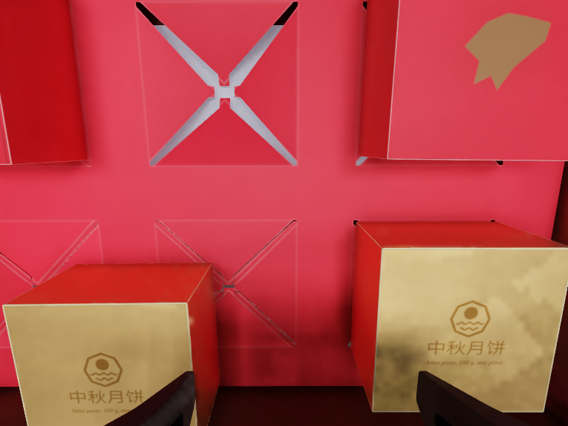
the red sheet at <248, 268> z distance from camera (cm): 18.3
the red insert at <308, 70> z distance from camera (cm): 16.2
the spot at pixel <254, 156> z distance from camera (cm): 17.2
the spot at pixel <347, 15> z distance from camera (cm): 15.7
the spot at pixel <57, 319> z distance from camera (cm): 13.6
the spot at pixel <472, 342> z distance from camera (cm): 13.8
